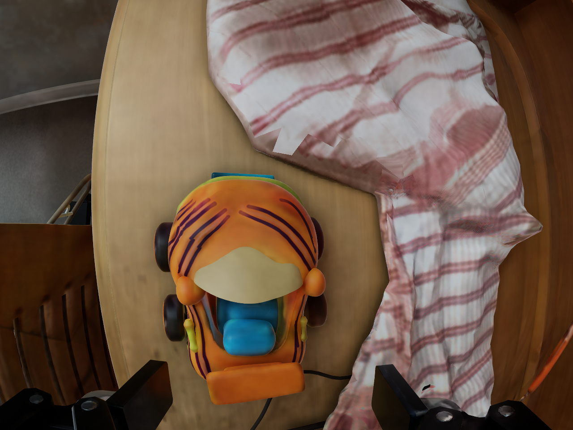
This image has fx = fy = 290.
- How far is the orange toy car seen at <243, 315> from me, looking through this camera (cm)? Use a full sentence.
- From the viewpoint of this photo, the orange toy car seen at <243, 315> is 14.3 cm away.
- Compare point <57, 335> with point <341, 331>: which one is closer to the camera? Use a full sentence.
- Measured from the camera, the closer of point <57, 335> and point <341, 331> is point <341, 331>.
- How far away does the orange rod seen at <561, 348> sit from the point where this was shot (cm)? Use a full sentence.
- As far as I can tell, the orange rod seen at <561, 348> is 18.9 cm from the camera.
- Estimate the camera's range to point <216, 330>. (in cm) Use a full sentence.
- The distance between the lens and point <216, 330> is 14.9 cm.
